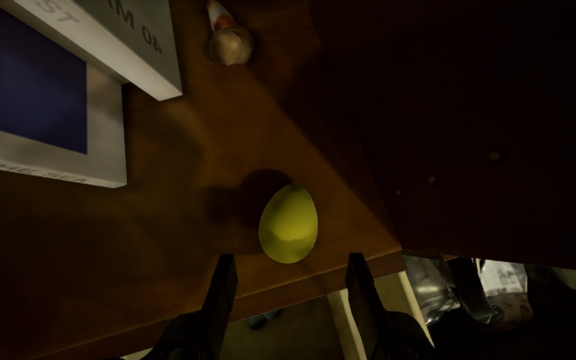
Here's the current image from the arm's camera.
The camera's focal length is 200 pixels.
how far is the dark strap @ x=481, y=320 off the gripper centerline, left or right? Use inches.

right 10 in

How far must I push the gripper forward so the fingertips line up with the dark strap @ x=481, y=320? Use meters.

0.08 m

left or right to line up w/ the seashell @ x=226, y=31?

left

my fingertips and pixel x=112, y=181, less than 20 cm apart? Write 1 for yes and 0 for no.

1

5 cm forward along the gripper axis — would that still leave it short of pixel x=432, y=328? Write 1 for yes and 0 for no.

1

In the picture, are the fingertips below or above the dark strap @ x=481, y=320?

above

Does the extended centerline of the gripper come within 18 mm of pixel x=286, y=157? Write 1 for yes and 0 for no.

0

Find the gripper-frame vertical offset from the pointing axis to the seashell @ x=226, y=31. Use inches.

up 5 in

